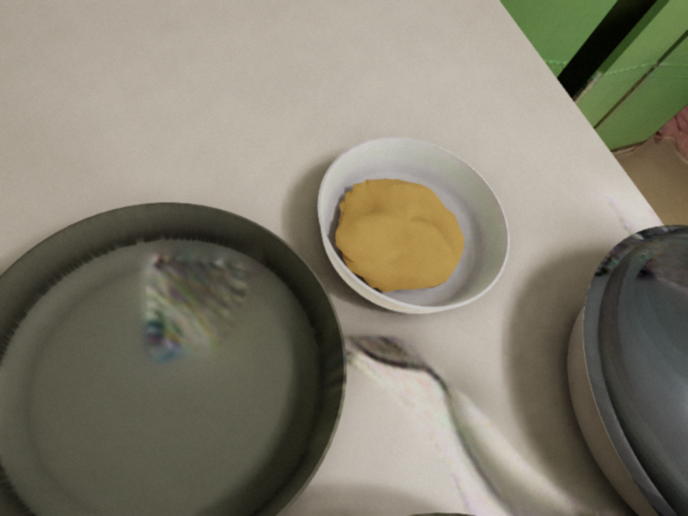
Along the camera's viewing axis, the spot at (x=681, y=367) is 28.3 cm out.
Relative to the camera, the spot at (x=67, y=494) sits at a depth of 25.9 cm.
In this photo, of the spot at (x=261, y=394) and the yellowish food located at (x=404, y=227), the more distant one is the yellowish food located at (x=404, y=227).
